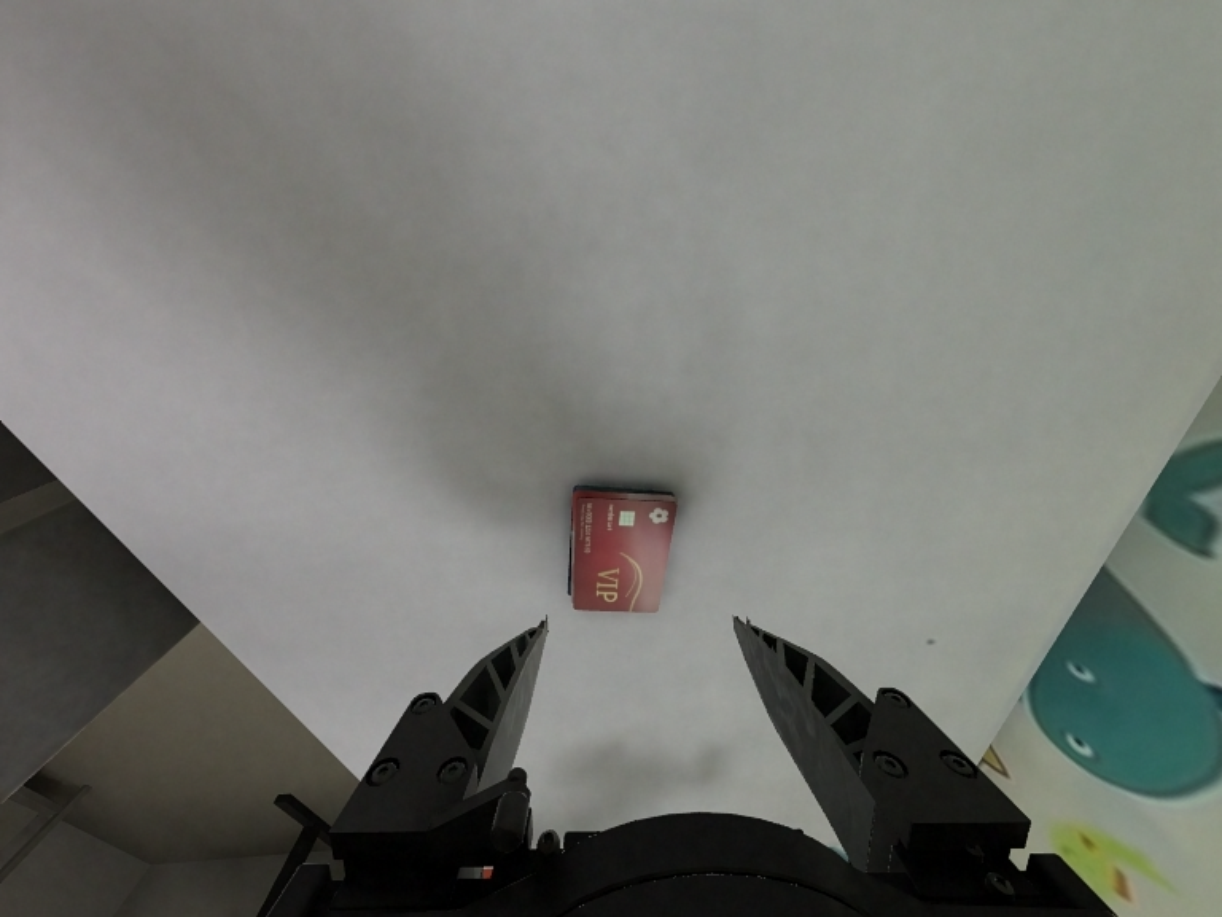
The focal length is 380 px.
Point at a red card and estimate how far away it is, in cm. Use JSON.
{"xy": [622, 537], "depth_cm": 21.1}
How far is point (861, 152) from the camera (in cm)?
14.1
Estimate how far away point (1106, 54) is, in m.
0.13
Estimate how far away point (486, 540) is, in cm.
22.7
